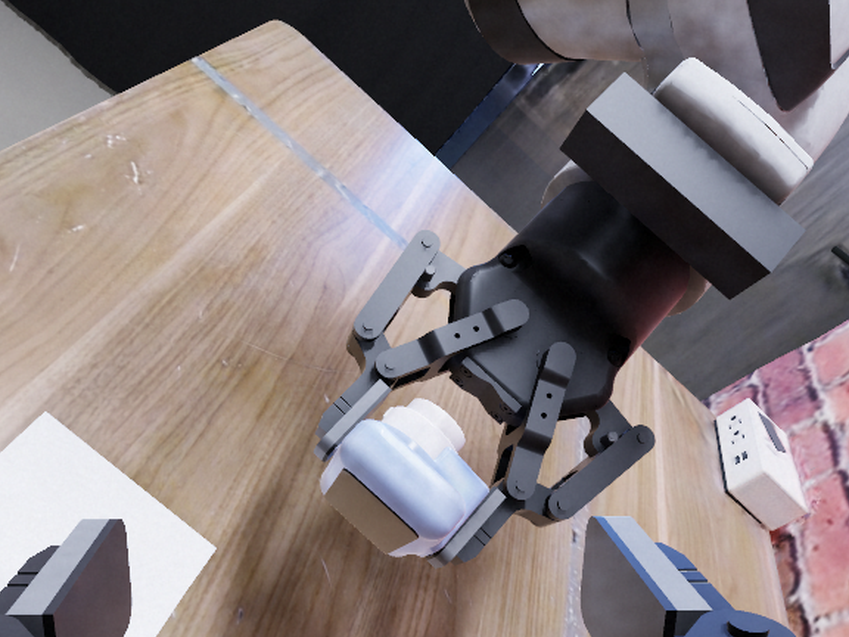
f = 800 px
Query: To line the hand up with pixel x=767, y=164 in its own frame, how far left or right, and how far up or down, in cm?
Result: 15.3 cm to the right and 7.6 cm up
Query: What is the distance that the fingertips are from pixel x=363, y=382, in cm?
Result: about 17.9 cm
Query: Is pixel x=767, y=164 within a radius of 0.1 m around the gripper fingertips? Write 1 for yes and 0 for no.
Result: 0
